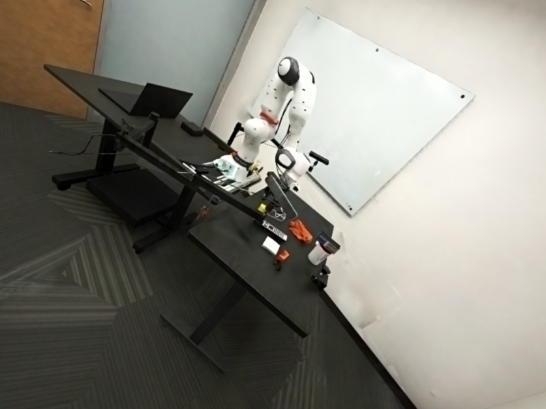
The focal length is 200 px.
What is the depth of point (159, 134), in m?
1.20
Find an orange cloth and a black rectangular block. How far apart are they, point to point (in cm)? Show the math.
Orange cloth: pixel (297, 224), depth ≈ 124.0 cm
Black rectangular block: pixel (326, 240), depth ≈ 103.0 cm
Difference across the image ≈ 14.9 cm
Depth difference = 124.0 - 103.0 = 21.0 cm
Total distance = √(difference across the image² + depth difference²) = √(14.9² + 21.0²) = 25.7 cm
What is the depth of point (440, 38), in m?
1.48
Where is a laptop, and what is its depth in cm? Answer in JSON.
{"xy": [156, 103], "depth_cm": 121.4}
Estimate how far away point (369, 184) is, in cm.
177.8
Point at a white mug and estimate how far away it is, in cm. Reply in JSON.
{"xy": [319, 255], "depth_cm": 103.3}
